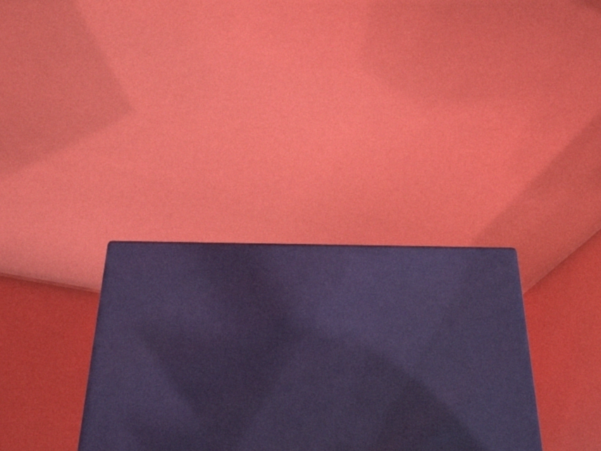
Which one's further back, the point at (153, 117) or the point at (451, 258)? The point at (153, 117) is the farther one.
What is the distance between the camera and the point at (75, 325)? Estimated at 297 mm.
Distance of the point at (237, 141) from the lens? It's 243 mm away.
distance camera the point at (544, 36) Close to 216 mm.
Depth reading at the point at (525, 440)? Close to 86 mm.
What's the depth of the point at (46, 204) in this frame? Somewhere near 263 mm.
